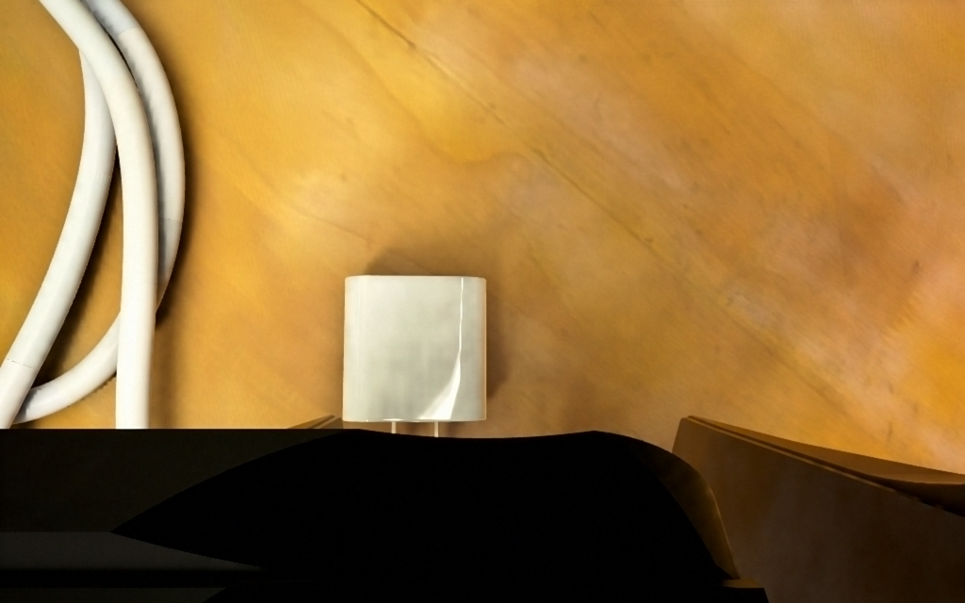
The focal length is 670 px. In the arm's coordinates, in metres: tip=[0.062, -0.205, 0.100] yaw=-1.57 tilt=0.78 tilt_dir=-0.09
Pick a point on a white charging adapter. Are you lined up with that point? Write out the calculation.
White charging adapter: pixel (414, 326)
Going straight down, the gripper lands at: (485, 412)
Error right in the picture ≈ -0.021 m
Error up in the picture ≈ 0.025 m
Picture right, in the arm's axes = (cos(yaw), sin(yaw)) = (cos(-1.57), sin(-1.57)) = (0.001, -1.000)
Picture up, in the arm's axes = (-sin(yaw), cos(yaw)) = (1.000, 0.001)
Move = error right × picture right + error up × picture up = -0.021 × (0.001, -1.000) + 0.025 × (1.000, 0.001) = (0.025, 0.021) m
Target = tip + move = (0.062, -0.205) + (0.025, 0.021) = (0.087, -0.184) m
Distance to move = √(0.025² + 0.021²) = 0.033 m
Lined up (within 0.02 m)? 0.033 ≥ 0.02, so no
